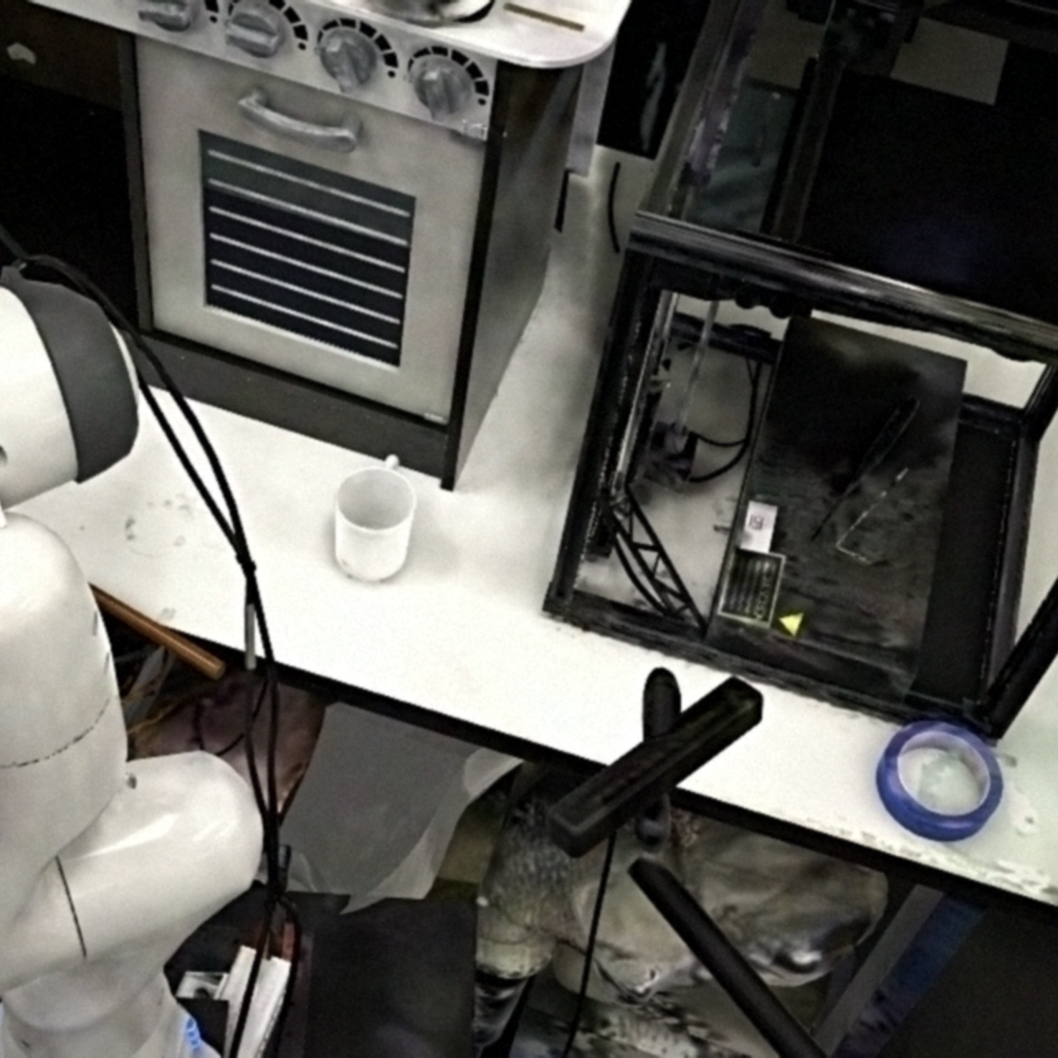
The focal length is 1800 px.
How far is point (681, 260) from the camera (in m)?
1.231
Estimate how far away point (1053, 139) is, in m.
1.406
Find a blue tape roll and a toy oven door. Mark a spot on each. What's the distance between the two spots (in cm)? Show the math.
Blue tape roll: at (918, 819), depth ≈ 149.5 cm
Toy oven door: at (235, 200), depth ≈ 150.3 cm
Gap across the image ≈ 76.8 cm
Depth gap = 150.3 - 149.5 = 0.8 cm
Total distance = sqrt(gap across the image^2 + depth gap^2) = sqrt(76.8^2 + 0.8^2) = 76.8 cm
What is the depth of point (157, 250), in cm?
157.3
